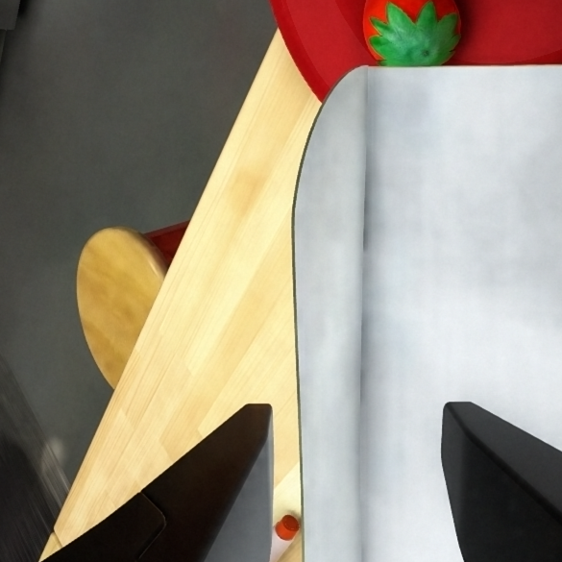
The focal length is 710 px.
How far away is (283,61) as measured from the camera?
1.317 feet

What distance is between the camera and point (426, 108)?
123 millimetres

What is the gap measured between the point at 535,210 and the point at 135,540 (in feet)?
0.278

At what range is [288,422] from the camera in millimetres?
473

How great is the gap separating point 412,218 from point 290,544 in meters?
0.424

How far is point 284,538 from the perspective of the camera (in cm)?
48.5

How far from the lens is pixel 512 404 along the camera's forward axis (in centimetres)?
12.9

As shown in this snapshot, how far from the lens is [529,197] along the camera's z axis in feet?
0.388

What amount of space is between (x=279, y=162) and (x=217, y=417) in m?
0.211

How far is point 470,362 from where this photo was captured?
13.1 cm

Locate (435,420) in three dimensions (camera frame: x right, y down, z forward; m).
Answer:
(0.030, 0.027, 0.138)

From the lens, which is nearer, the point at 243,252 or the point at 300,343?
the point at 300,343

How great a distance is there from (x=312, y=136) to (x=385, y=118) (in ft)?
0.068

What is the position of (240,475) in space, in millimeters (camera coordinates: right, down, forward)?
(-5, 22, 80)

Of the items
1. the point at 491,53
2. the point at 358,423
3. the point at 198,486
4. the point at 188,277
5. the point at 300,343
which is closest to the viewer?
the point at 198,486

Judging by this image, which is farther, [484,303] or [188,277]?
[188,277]

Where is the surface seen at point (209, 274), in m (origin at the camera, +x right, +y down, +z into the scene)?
(-0.050, -0.005, 0.499)

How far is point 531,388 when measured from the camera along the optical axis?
12.7 cm

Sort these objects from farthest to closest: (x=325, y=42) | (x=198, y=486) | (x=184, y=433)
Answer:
(x=184, y=433), (x=325, y=42), (x=198, y=486)

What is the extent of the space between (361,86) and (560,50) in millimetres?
196

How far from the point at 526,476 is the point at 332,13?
312mm

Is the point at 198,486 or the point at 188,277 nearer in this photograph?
the point at 198,486

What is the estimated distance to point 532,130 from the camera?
0.115 m
